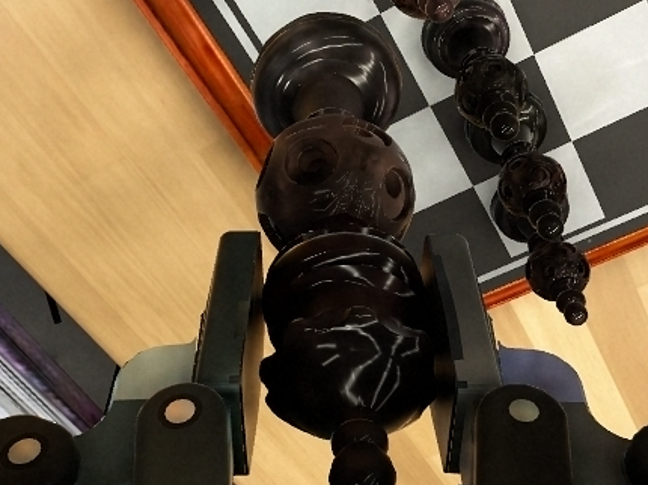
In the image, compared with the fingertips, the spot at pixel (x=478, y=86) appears higher.
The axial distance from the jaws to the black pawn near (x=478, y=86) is 9.9 centimetres.
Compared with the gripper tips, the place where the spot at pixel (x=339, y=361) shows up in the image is lower.
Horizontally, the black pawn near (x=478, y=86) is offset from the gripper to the right.
